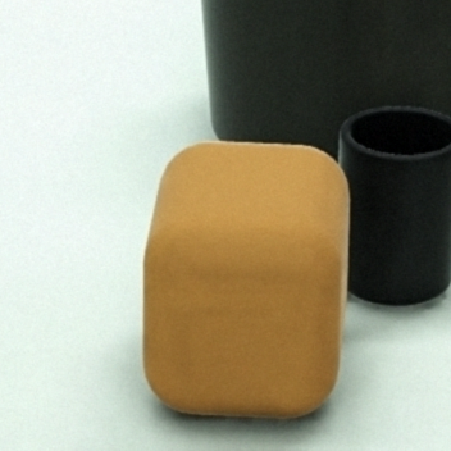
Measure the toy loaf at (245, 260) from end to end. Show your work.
Real span ≈ 6.5 cm
Edge pixels: (238, 416), (251, 142)
Span in pixels = sqrt((251 - 238)^2 + (416 - 142)^2) = 274 px
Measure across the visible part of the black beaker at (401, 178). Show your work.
Real span ≈ 4.8 cm
Edge pixels: (401, 106), (401, 306)
Span in pixels = 306 - 106 = 200 px
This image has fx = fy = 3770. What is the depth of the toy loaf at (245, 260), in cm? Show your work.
Distance = focal length * real span / span in pixels = 3770 * 6.5 / 274 = 89.4 cm
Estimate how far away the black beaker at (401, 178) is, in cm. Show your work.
Distance = focal length * real span / span in pixels = 3770 * 4.8 / 200 = 90.5 cm
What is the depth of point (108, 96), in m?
1.00
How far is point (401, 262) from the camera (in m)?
0.89
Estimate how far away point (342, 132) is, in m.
0.89
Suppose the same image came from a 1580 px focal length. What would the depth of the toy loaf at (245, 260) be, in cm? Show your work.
Distance = focal length * real span / span in pixels = 1580 * 6.5 / 274 = 37.5 cm
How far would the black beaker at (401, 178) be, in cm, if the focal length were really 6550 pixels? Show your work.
Distance = focal length * real span / span in pixels = 6550 * 4.8 / 200 = 157.2 cm
